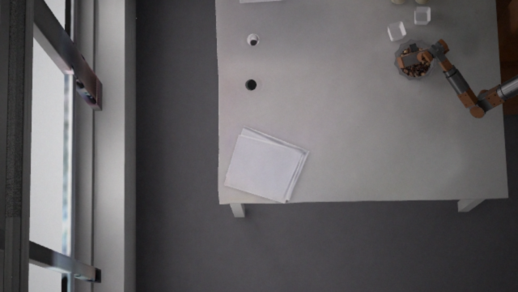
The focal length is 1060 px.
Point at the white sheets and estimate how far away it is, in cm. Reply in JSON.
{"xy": [275, 168], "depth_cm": 442.7}
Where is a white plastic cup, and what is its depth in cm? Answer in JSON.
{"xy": [421, 19], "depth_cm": 453.4}
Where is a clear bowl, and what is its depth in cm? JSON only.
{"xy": [401, 47], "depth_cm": 446.0}
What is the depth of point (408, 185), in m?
4.406
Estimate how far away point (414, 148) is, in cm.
443.4
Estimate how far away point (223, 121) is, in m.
4.474
